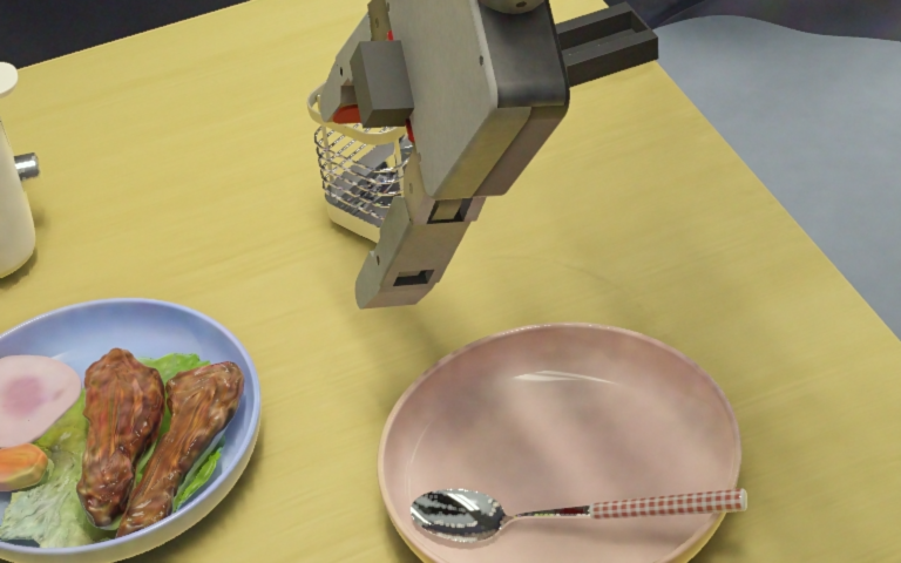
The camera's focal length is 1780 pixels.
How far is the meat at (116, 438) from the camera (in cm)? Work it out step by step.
True size ≈ 4.1 cm
Endpoints: (86, 436), (155, 441)
Apparent size = sqrt((155 - 86)^2 + (441 - 436)^2) = 69 px
Depth = focal length * true size / apparent size = 1780 * 4.1 / 69 = 105.8 cm
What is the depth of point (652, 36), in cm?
133.9
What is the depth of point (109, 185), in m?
1.30
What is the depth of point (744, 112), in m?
2.47
